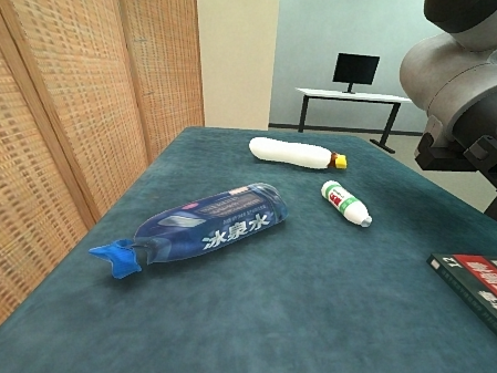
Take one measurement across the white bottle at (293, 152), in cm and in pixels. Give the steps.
Actual span ≈ 22.7 cm
Endpoints: (249, 145), (335, 160)
Span in the image = √((335 − 249)² + (160 − 145)²) = 87 px
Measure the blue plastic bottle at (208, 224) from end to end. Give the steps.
Actual span ≈ 20.6 cm
Endpoints: (132, 249), (283, 200)
Span in the image = √((283 − 132)² + (249 − 200)²) = 159 px
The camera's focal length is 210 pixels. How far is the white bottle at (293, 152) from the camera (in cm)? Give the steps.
Depth = focal length × actual span ÷ span in the image = 210 × 22.7 ÷ 87 = 54.8 cm
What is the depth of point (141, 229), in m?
0.242
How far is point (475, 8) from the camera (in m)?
0.230
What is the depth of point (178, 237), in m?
0.243
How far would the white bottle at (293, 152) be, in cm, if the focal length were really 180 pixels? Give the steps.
Depth = focal length × actual span ÷ span in the image = 180 × 22.7 ÷ 87 = 47.0 cm
